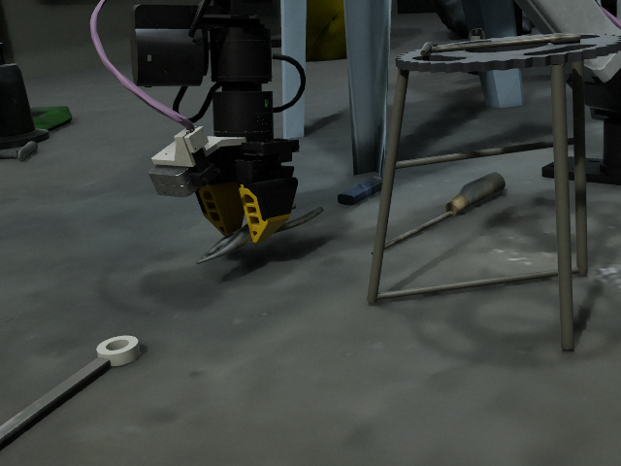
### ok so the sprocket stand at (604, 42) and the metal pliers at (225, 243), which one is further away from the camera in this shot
metal pliers

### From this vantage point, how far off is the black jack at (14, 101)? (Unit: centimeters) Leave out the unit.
158.3

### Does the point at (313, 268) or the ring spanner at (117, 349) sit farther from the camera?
point at (313, 268)

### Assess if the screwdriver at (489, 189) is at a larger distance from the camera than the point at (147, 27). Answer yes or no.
yes

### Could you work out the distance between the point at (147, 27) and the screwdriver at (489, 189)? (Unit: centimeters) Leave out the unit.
42.5

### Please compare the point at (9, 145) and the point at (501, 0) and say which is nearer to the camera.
point at (501, 0)

